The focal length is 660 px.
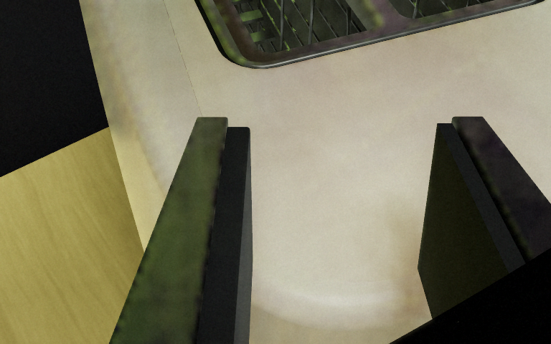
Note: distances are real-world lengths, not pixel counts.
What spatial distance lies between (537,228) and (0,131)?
1.445 feet

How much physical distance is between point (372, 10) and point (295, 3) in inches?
2.39

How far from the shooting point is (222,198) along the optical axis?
7.2cm

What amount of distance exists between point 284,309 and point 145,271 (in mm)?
55

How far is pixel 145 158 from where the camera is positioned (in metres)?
0.134

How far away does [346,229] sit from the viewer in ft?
0.388

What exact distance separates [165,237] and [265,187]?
60 millimetres

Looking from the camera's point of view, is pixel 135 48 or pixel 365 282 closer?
pixel 365 282

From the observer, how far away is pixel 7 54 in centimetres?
41.8

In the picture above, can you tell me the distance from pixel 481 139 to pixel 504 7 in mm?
90

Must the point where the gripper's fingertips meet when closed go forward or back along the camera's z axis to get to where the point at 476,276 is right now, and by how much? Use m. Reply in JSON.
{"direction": "back", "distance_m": 0.024}

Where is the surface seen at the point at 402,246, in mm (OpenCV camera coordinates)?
(22, 13, 116)

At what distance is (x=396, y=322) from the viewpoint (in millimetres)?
112

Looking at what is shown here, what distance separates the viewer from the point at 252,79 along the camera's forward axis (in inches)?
5.55

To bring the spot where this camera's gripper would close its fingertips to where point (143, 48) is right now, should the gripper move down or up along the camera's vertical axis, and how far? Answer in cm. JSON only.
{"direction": "up", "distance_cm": 3.1}

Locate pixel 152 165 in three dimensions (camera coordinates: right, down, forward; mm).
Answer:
(-24, -1, 130)

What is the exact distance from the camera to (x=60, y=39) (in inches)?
17.16

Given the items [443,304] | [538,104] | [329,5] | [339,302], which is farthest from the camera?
[329,5]

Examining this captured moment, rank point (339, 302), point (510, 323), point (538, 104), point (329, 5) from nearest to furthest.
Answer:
point (510, 323) < point (339, 302) < point (538, 104) < point (329, 5)

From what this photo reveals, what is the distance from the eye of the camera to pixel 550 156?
0.130 metres

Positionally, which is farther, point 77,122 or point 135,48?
point 77,122

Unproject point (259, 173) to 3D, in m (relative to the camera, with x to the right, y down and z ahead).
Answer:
(-0.003, 0.000, 0.126)

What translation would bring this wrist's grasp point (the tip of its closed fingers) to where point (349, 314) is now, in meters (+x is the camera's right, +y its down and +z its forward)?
(0.004, 0.020, 0.016)

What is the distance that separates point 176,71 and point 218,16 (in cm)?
2.2

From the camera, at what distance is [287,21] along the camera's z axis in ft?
0.755

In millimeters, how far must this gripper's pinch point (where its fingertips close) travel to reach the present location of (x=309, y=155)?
35

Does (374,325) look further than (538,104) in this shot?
No
